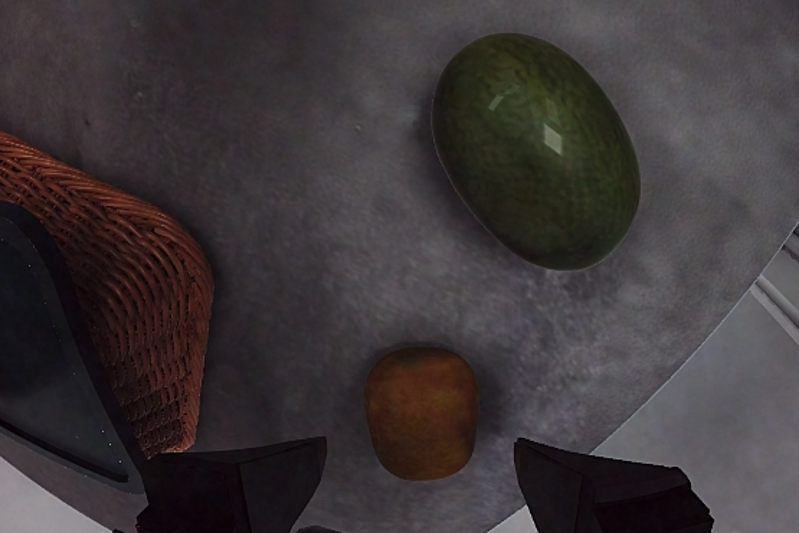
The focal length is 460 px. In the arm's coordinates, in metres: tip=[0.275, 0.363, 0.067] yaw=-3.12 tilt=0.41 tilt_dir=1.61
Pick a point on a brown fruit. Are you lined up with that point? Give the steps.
Brown fruit: at (428, 442)
Spot straight below the gripper: (419, 425)
Error right in the image ~ 0.004 m
Error up in the image ~ -0.010 m
Image right, in the arm's axes = (cos(yaw), sin(yaw)) = (cos(-3.12), sin(-3.12)) = (-1.000, -0.022)
Image up, in the arm's axes = (-sin(yaw), cos(yaw)) = (0.022, -1.000)
Move = error right * image right + error up * image up = 0.004 * (-1.000, -0.022) + (-0.010) * (0.022, -1.000) = (-0.004, 0.010) m
Target = tip + move = (0.275, 0.363) + (-0.004, 0.010) = (0.271, 0.373) m
Distance to move = sqrt((-0.004)**2 + 0.010**2) = 0.011 m
Lined up (within 0.02 m)? 0.011 < 0.02, so yes
